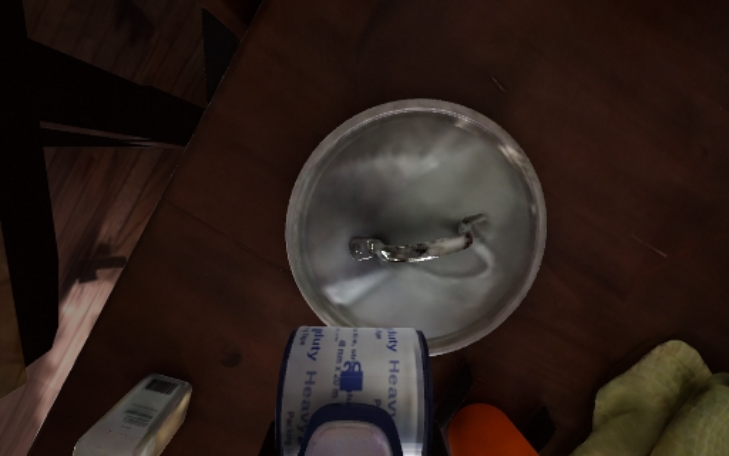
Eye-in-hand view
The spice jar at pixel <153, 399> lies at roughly 0.278 m from the camera.
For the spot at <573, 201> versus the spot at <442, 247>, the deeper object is the spot at <573, 201>.
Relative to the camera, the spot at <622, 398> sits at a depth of 0.304 m.
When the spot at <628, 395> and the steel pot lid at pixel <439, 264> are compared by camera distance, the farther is the spot at <628, 395>.
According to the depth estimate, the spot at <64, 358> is 1.113 m from the camera.
